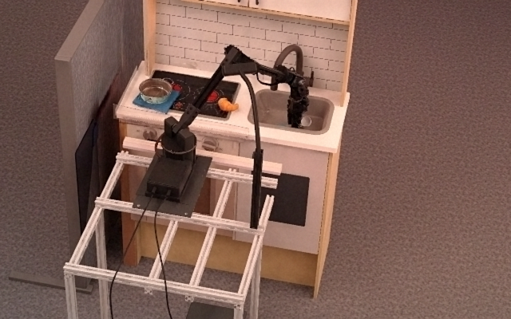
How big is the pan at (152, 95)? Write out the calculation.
Actual size ≈ 9.5 cm
Opposite edges: (139, 90), (171, 90)
Size in pixels = 171 − 139 = 32 px
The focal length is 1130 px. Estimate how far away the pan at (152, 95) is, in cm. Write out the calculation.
Depth = focal length × actual size / size in pixels = 1130 × 9.5 / 32 = 335.5 cm
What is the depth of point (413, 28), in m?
4.93
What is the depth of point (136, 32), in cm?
374.1
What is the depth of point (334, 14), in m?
3.22
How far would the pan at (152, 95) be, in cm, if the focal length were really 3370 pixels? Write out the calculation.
Depth = focal length × actual size / size in pixels = 3370 × 9.5 / 32 = 1000.5 cm
